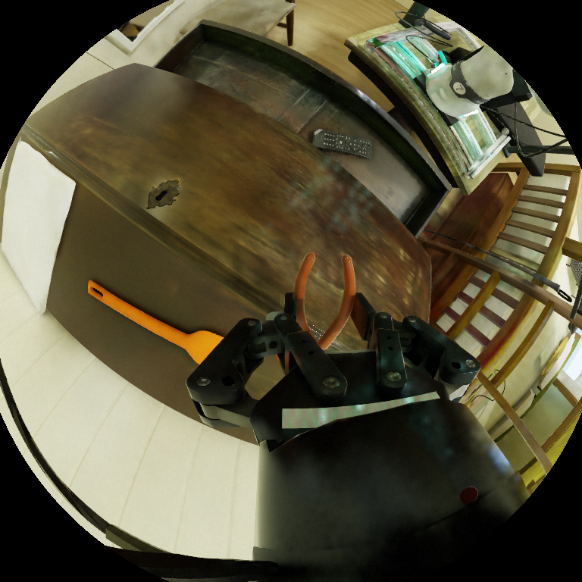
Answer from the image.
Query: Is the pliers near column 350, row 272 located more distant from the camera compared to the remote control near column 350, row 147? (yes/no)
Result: No.
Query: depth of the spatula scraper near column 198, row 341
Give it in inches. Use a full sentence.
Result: The spatula scraper near column 198, row 341 has a depth from the camera of 9.5 inches.
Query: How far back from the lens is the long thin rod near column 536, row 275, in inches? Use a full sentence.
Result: The estimated depth of the long thin rod near column 536, row 275 from the camera is 17.1 inches.
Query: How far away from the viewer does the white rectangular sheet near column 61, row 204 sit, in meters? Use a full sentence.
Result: Along the camera's viewing axis, the white rectangular sheet near column 61, row 204 is 0.166 meters out.
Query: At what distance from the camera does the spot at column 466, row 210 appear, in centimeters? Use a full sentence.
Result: The camera is separated from the spot at column 466, row 210 by 102.9 centimeters.
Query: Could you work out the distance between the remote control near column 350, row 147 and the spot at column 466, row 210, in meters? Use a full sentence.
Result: The distance of the remote control near column 350, row 147 from the spot at column 466, row 210 is about 1.155 meters.
